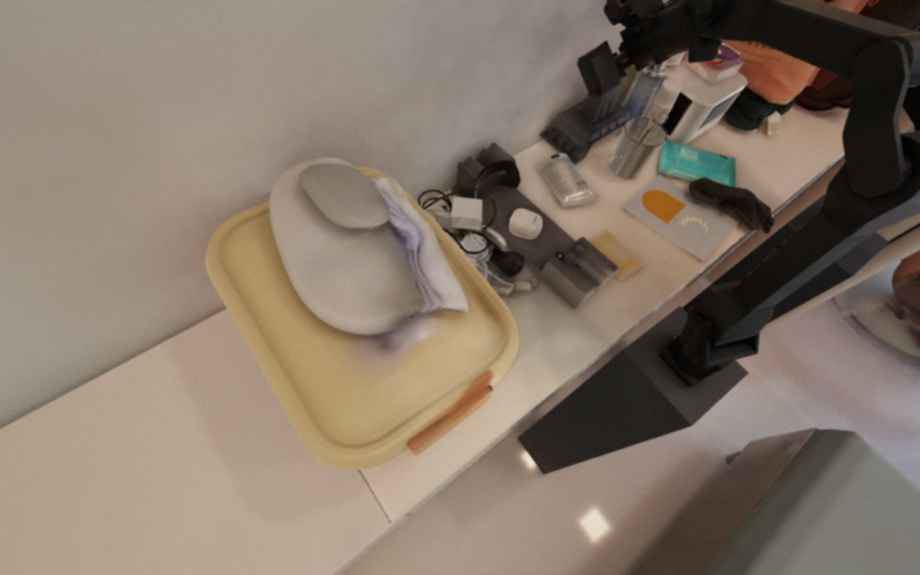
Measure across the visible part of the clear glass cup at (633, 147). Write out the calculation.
Actual size: about 7.3 cm
Edge pixels: (618, 139), (653, 158)
Size in pixels = sqrt((653 - 618)^2 + (158 - 139)^2) = 40 px
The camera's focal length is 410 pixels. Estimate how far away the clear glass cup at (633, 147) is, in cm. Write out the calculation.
Distance from the camera = focal length * actual size / size in pixels = 410 * 7.3 / 40 = 74.8 cm
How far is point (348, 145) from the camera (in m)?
0.565
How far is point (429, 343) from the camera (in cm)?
40.4
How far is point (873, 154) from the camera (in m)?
0.324
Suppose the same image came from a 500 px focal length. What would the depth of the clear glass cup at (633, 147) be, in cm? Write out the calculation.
Distance from the camera = focal length * actual size / size in pixels = 500 * 7.3 / 40 = 91.2 cm
